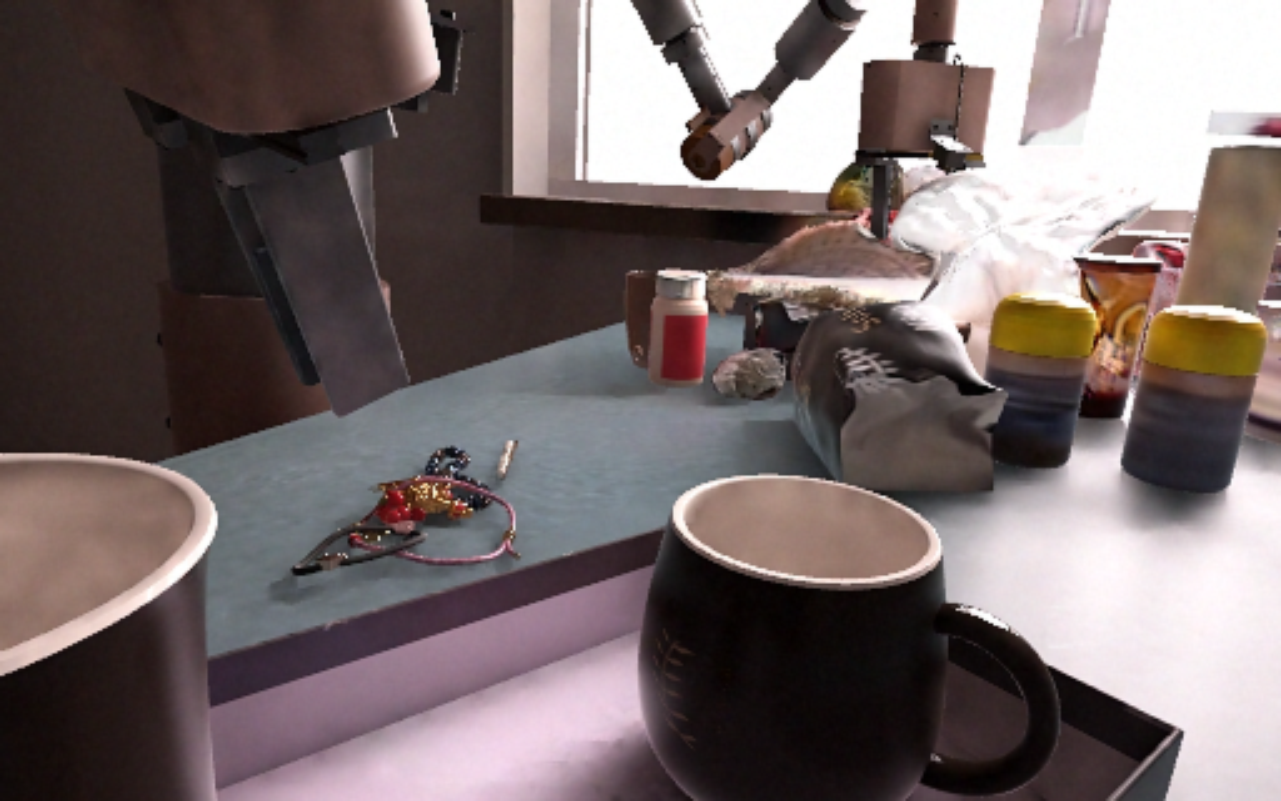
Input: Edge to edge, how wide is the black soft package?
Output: 0.14 meters
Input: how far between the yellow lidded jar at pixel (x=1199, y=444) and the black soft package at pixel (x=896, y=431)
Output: It's about 0.19 meters.
